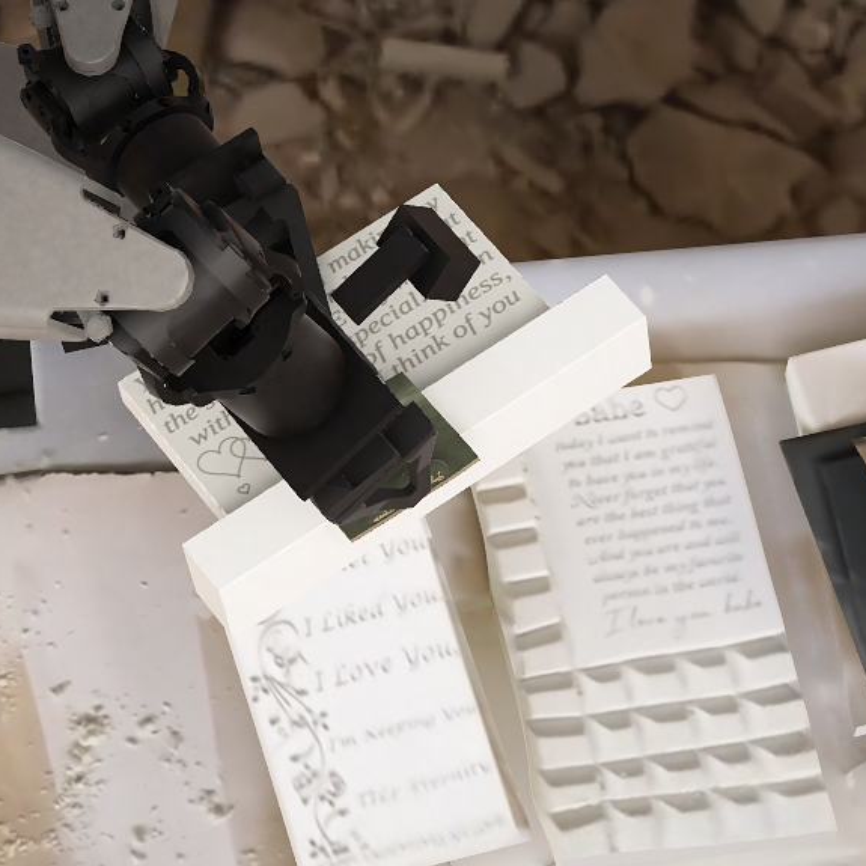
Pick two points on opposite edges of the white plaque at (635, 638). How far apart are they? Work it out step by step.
Physical size ≈ 15.0 cm
Opposite edges: (509, 672), (776, 602)
Apparent size = √((776 - 509)² + (672 - 602)²) = 276 px
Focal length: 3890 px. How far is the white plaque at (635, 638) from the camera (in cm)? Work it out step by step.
Distance from the camera = focal length · physical size / apparent size = 3890 · 15.0 / 276 = 211.4 cm
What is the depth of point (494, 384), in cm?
194.5
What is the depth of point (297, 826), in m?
1.988
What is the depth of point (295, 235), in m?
2.008
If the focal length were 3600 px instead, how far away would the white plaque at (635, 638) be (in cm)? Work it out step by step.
Distance from the camera = focal length · physical size / apparent size = 3600 · 15.0 / 276 = 195.7 cm
